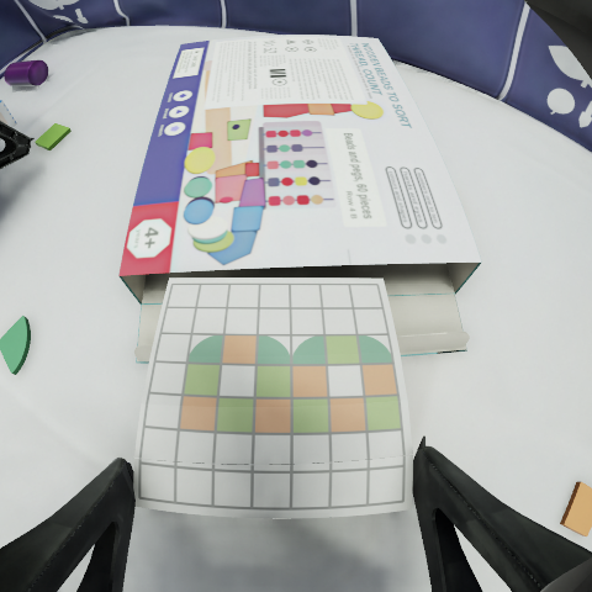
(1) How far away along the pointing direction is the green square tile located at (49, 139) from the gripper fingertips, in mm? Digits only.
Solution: 208
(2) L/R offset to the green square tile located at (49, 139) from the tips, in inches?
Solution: left by 7.2
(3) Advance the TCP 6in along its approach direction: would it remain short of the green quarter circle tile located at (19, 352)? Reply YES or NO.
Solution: NO
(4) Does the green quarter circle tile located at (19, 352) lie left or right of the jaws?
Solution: left
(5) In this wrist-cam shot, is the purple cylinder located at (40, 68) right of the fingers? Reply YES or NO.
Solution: NO
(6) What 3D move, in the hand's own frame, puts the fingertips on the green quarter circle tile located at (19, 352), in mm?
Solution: left by 140, down by 10, forward by 70
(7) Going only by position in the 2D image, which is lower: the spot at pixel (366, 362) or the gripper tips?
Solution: the gripper tips
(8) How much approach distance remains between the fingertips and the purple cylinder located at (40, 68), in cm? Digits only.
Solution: 30.0
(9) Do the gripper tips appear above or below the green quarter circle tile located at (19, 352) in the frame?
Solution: below
